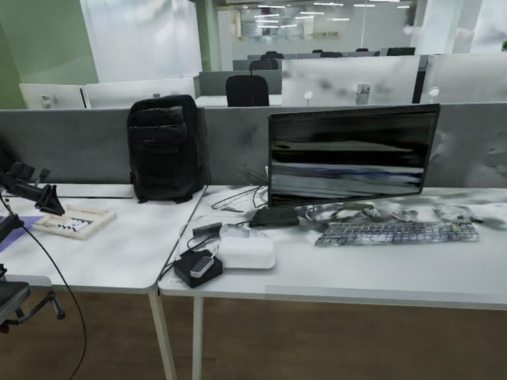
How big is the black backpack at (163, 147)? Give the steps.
Real size ~ 47.8 cm
Edges: (159, 97), (169, 201)
Size in the image = sqrt((169 - 159)**2 + (201 - 97)**2) = 104 px
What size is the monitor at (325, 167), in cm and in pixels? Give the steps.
Real size ~ 60.8 cm
Edges: (268, 171), (428, 161)
Size in the image = sqrt((428 - 268)**2 + (171 - 161)**2) = 160 px
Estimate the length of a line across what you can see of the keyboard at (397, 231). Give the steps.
Real size ~ 56.9 cm
Edges: (322, 234), (475, 229)
Size in the image = sqrt((475 - 322)**2 + (234 - 229)**2) = 153 px
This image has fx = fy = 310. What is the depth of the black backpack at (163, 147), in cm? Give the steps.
Distance from the camera = focal length * real size / size in the image = 310 * 47.8 / 104 = 142.5 cm
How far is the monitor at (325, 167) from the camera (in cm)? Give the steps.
Distance from the camera = focal length * real size / size in the image = 310 * 60.8 / 160 = 117.8 cm
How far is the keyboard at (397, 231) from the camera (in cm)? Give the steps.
Distance from the camera = focal length * real size / size in the image = 310 * 56.9 / 153 = 115.3 cm
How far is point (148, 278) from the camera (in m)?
0.98
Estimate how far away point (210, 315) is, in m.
1.74
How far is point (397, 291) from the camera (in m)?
0.90
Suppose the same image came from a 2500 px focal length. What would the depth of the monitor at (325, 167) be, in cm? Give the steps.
Distance from the camera = focal length * real size / size in the image = 2500 * 60.8 / 160 = 950.0 cm
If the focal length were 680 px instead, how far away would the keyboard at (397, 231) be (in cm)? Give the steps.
Distance from the camera = focal length * real size / size in the image = 680 * 56.9 / 153 = 252.9 cm
